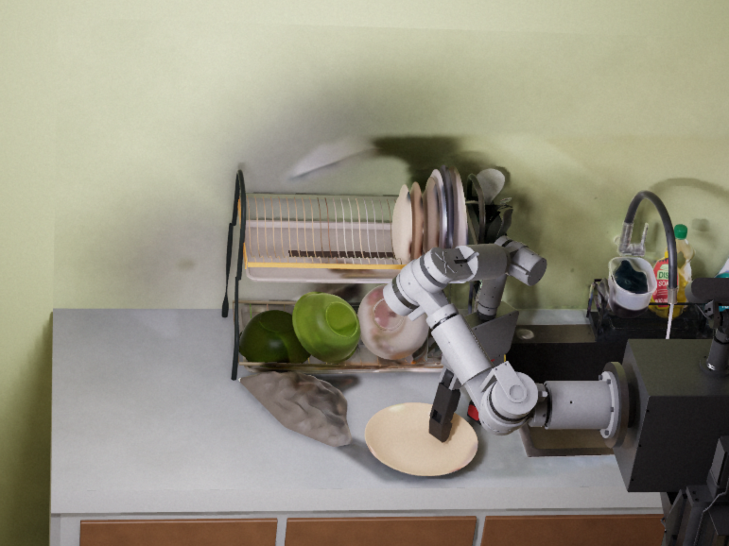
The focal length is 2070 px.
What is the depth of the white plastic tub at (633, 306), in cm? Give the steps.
Real size ≈ 15.2 cm
Opposite edges: (632, 256), (632, 318)
Size in the image = 318 - 256 = 62 px
Distance = focal length * real size / size in the image = 2070 * 15.2 / 62 = 507.5 cm
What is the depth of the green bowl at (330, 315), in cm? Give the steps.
Real size ≈ 15.8 cm
Opposite edges: (292, 316), (360, 338)
Size in the image = sqrt((360 - 292)^2 + (338 - 316)^2) = 71 px
Distance = focal length * real size / size in the image = 2070 * 15.8 / 71 = 460.6 cm
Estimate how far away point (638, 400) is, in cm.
397.4
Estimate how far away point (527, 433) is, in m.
4.570
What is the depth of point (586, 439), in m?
4.919
